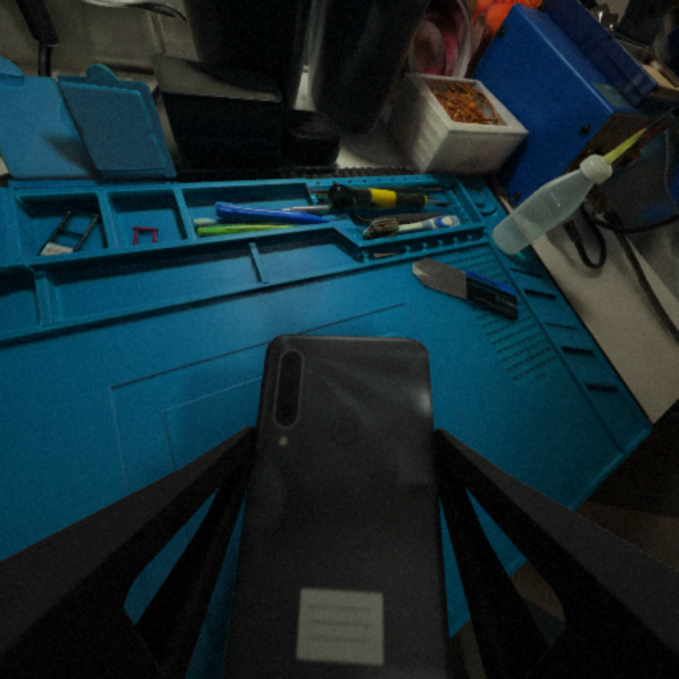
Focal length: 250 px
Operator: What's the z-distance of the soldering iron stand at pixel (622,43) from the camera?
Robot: Around 24.0 centimetres.
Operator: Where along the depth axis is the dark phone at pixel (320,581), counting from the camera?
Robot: Around 8.8 centimetres.
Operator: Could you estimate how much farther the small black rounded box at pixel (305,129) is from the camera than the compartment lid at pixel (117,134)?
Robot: Around 6.3 centimetres.
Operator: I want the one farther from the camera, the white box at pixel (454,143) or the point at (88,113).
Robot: The white box at pixel (454,143).
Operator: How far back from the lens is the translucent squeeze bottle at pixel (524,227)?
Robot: Around 23.7 centimetres.
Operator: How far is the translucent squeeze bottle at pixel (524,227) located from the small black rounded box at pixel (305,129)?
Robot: Around 21.7 centimetres.
